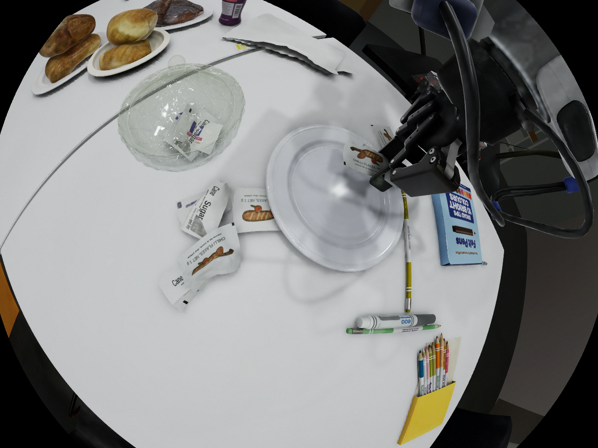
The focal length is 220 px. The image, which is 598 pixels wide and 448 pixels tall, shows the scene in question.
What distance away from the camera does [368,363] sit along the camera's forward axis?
0.688 ft

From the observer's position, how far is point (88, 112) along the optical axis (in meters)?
0.160

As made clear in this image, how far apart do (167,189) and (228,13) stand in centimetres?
37.2

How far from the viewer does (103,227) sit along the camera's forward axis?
0.151m

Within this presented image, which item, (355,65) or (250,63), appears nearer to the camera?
(250,63)

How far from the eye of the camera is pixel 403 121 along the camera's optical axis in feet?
0.654

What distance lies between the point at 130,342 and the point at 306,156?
0.278 m

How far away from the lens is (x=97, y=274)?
0.138m

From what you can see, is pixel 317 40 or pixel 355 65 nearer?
pixel 317 40

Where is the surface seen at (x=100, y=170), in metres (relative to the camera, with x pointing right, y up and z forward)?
(-0.218, 0.059, 0.159)

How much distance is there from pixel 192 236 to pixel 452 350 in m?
0.432

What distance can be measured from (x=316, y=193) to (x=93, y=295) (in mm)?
264

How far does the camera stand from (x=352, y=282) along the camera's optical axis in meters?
0.229

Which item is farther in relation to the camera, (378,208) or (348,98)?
(348,98)

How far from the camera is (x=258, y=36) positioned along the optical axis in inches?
11.13

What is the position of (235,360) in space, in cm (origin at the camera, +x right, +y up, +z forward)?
(-5.9, -12.7, 16.7)

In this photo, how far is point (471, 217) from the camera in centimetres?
34.1

